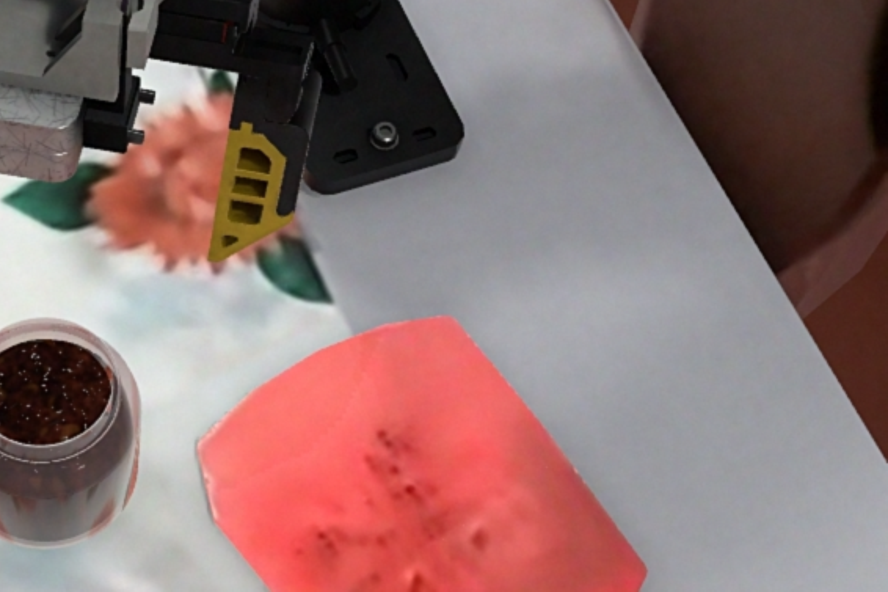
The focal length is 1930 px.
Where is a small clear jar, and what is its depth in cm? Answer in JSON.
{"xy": [7, 429], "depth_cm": 66.0}
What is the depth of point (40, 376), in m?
0.673
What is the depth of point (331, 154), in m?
0.781
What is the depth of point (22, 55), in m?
0.537
